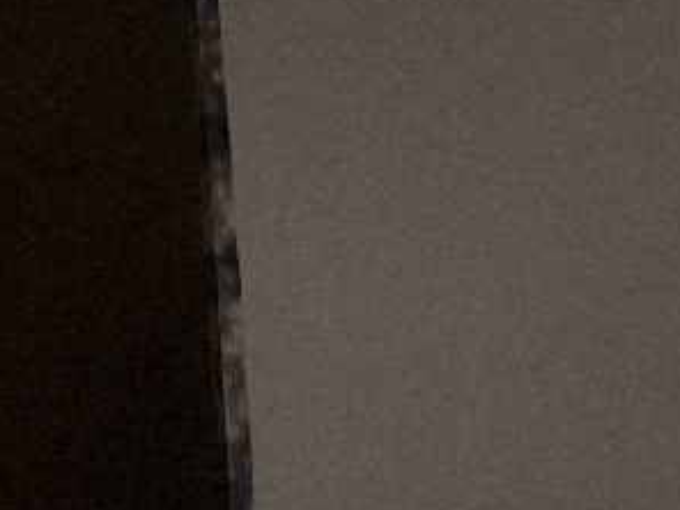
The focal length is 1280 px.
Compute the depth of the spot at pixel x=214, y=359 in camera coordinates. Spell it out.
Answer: one hundred thirty-four millimetres
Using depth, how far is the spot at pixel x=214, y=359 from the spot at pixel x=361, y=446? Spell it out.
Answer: one hundred eighty-seven millimetres
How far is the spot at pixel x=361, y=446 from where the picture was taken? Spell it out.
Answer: three hundred sixteen millimetres
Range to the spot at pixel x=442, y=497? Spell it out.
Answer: three hundred twenty millimetres
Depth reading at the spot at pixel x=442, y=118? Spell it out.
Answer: three hundred forty-eight millimetres
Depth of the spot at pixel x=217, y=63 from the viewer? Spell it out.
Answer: one hundred forty-two millimetres
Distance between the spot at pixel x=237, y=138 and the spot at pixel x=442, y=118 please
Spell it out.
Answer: fifty-eight millimetres
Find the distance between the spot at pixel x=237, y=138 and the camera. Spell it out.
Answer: three hundred twenty-eight millimetres
